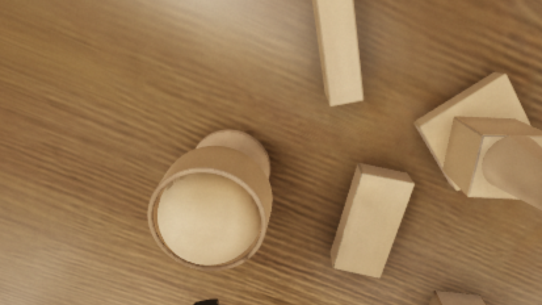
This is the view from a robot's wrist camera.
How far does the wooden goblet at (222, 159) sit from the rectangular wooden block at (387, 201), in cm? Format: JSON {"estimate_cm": 9.1}
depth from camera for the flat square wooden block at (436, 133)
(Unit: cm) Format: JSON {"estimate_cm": 17.5}
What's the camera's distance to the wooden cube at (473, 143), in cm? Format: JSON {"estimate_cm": 15.1}
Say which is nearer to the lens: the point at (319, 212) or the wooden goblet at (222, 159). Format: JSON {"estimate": "wooden goblet at (222, 159)"}
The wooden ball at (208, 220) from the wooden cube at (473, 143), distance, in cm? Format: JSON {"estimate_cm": 11.4}
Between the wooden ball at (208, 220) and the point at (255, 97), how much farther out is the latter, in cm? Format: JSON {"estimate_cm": 5.3}
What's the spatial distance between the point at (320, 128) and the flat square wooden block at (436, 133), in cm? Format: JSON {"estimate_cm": 5.7}
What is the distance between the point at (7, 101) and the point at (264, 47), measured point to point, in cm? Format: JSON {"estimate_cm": 13.4}
